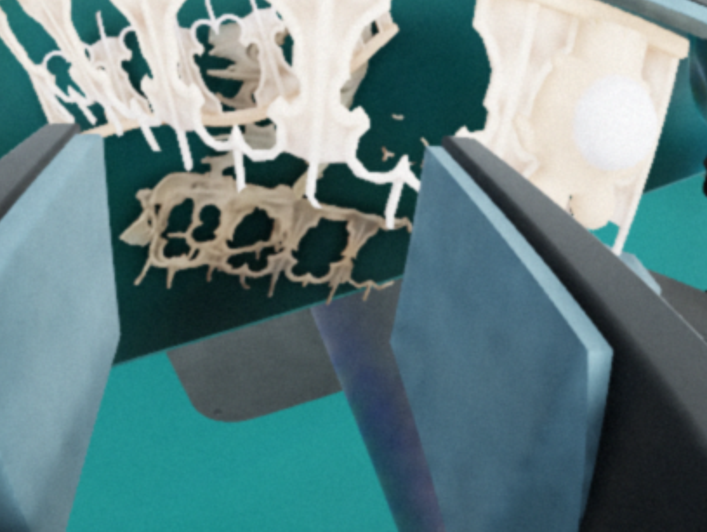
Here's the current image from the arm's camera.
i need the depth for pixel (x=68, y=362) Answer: From the viewpoint of this photo, pixel (x=68, y=362) is 4.8 centimetres away.
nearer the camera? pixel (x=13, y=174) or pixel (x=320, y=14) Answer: Weighing pixel (x=13, y=174) against pixel (x=320, y=14) for camera distance, the nearer is pixel (x=13, y=174).
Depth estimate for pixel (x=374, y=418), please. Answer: The estimated depth of pixel (x=374, y=418) from the camera is 42.7 centimetres.
